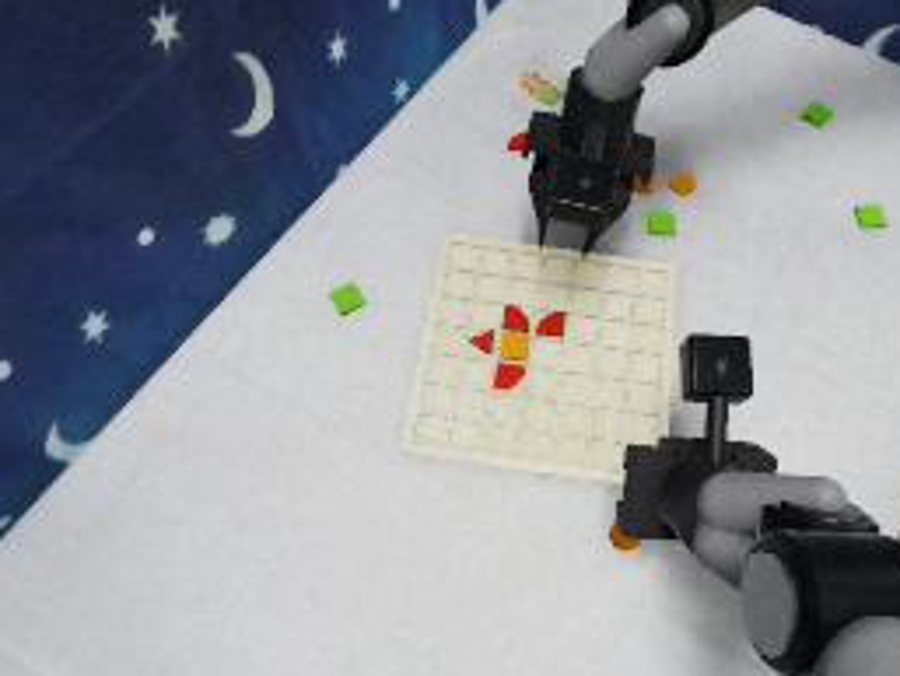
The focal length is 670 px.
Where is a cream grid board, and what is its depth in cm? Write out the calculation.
Pixel: (600, 373)
Edge pixels: (424, 342), (672, 378)
Span in the image = sqrt((672 - 424)**2 + (378 - 342)**2) = 251 px
Real span ~ 22.0 cm
Distance = focal length * real span / span in the image = 670 * 22.0 / 251 = 58.7 cm
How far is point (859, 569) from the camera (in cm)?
27.9
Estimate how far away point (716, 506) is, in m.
0.386
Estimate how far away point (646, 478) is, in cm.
45.0
